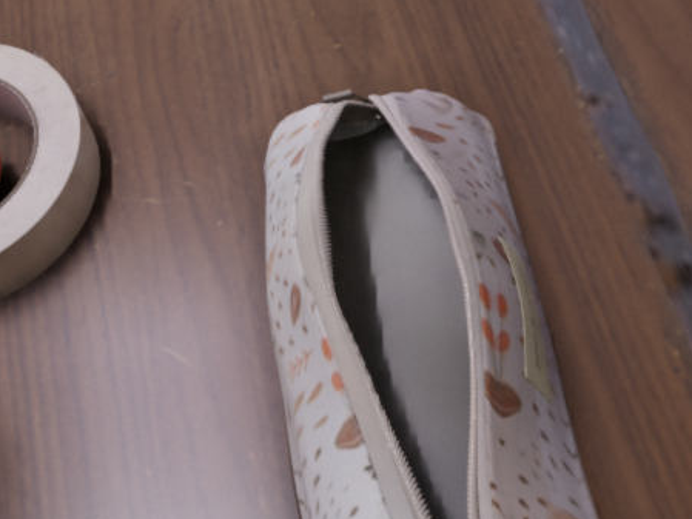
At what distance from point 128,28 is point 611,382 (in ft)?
0.84

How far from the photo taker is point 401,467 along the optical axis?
0.29 m

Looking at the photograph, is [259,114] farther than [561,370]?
Yes

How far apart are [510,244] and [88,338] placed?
0.510 ft

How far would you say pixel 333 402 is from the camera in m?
0.31

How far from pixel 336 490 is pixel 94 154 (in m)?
0.18

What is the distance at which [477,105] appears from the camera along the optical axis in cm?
40.1

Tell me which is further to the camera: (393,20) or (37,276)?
(393,20)

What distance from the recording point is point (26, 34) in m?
0.45

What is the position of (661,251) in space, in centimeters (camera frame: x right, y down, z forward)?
(11.3, -0.3, 36.0)

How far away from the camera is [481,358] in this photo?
29.8 cm

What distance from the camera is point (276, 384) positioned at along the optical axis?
35.0cm

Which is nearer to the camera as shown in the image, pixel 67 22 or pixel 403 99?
pixel 403 99

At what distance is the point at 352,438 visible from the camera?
0.986ft

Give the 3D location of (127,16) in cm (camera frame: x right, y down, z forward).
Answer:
(-9.7, -10.8, 44.5)

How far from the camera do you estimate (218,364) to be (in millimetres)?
356

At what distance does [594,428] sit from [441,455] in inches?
2.00

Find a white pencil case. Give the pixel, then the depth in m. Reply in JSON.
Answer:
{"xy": [407, 268], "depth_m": 0.366}
